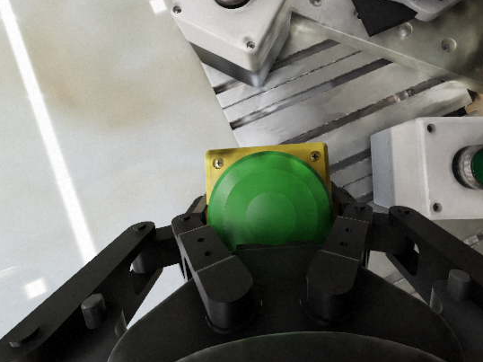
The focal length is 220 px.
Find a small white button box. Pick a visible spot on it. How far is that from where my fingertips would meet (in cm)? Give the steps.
Where the fingertips would meet: pixel (271, 197), depth ≈ 15.4 cm
Small white button box: pixel (419, 180), depth ≈ 15.1 cm
Forward = object depth - fingertip depth = 15.1 - 15.4 = -0.3 cm
Right of the fingertips ≈ 10.1 cm
Down from the fingertips ≈ -1.2 cm
Straight-line distance = sqrt(forward^2 + right^2 + down^2) = sqrt((-0.3)^2 + 10.1^2 + (-1.2)^2) = 10.2 cm
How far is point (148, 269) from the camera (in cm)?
9.9
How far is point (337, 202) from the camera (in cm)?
11.9
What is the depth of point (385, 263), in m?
0.215
